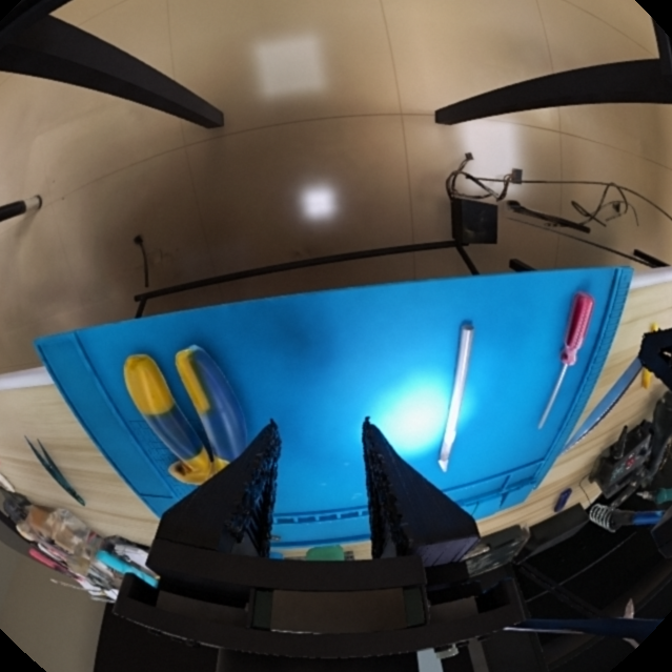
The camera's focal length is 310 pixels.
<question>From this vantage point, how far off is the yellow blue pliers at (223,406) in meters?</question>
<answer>0.158 meters</answer>
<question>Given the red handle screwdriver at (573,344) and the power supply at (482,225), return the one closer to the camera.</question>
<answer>the red handle screwdriver</answer>
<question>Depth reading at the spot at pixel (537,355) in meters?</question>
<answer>0.187 meters</answer>
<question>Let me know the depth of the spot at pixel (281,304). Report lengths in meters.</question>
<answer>0.150 meters</answer>
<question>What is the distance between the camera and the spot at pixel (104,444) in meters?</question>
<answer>0.195 meters</answer>
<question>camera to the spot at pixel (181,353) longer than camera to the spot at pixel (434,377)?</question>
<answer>no</answer>
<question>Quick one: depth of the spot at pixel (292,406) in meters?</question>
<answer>0.185 meters</answer>
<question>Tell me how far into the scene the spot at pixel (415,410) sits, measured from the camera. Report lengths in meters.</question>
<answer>0.197 meters</answer>
